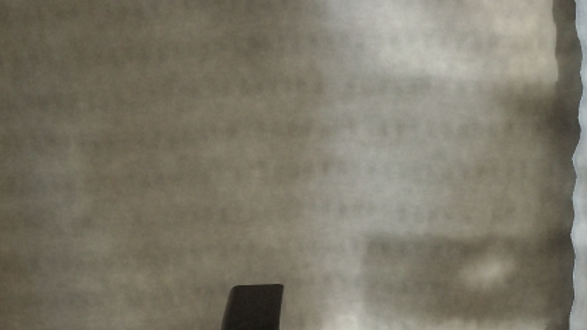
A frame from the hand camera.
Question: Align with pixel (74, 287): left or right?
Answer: Going by the photo, left.

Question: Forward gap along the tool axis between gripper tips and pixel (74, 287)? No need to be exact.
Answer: Estimated 1 centimetre.

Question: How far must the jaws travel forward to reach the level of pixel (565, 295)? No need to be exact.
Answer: Close to 1 centimetre.

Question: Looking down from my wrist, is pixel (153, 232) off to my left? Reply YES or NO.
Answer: YES

